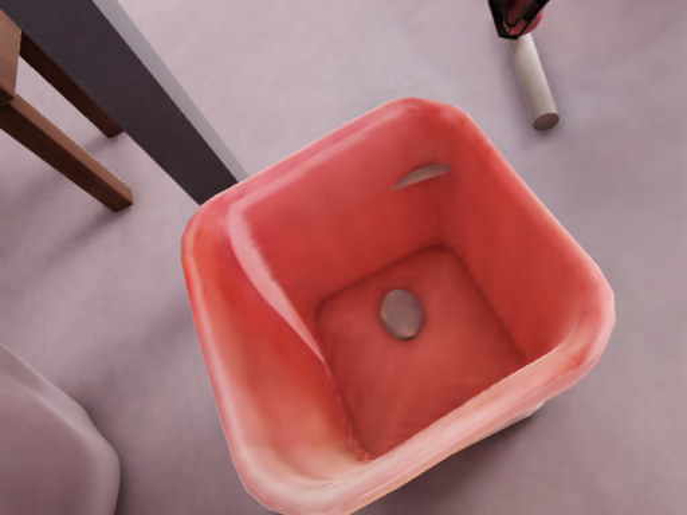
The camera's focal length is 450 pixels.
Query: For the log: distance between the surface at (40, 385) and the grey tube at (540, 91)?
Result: 56.3 centimeters
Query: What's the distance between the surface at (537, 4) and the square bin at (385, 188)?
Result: 15.0 centimeters
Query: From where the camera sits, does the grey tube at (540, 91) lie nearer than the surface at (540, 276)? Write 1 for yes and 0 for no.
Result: 0
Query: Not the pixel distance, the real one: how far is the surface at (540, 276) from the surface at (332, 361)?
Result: 20.5 centimeters
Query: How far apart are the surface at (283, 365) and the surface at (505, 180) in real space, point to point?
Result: 18.8 centimeters
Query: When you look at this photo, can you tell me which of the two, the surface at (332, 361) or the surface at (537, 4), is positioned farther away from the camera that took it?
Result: the surface at (332, 361)
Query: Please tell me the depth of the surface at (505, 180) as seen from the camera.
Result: 23.8 centimeters
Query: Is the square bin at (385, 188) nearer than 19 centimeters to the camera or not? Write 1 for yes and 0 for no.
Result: 0
